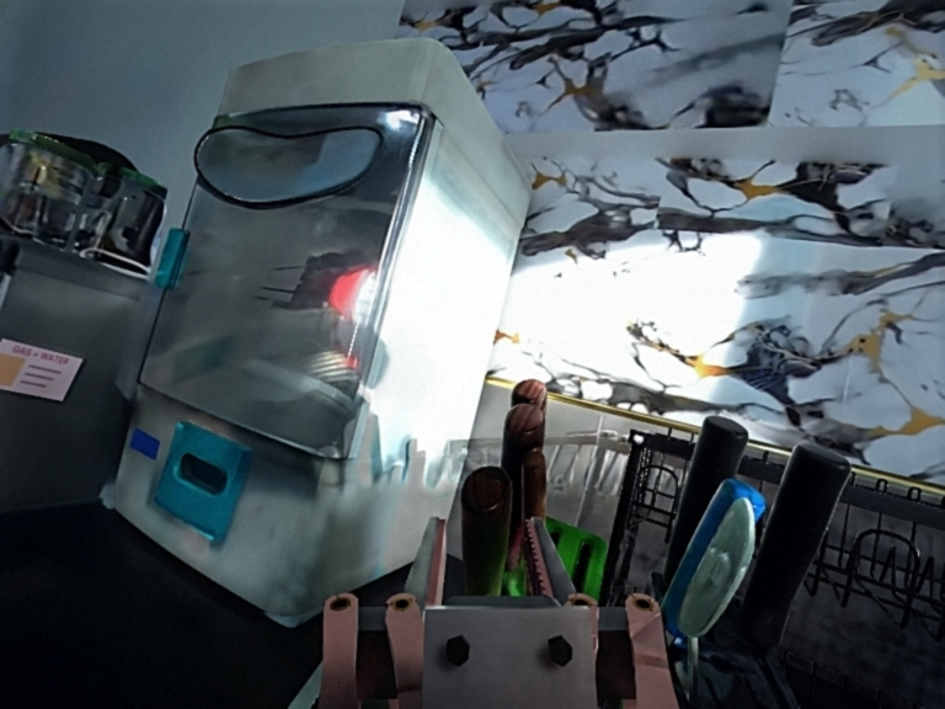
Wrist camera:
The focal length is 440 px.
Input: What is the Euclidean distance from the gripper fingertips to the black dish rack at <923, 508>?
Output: 330 millimetres
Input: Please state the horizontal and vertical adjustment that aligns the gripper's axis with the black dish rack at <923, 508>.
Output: 310 millimetres right; 38 millimetres down
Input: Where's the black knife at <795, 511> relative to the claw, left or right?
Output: right
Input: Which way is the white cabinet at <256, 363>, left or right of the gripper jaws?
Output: left
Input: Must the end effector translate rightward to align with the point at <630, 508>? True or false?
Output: true
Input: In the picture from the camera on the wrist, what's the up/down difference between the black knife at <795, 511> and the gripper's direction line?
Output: 2 millimetres up
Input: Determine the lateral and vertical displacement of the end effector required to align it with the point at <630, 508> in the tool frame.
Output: 138 millimetres right; 81 millimetres down
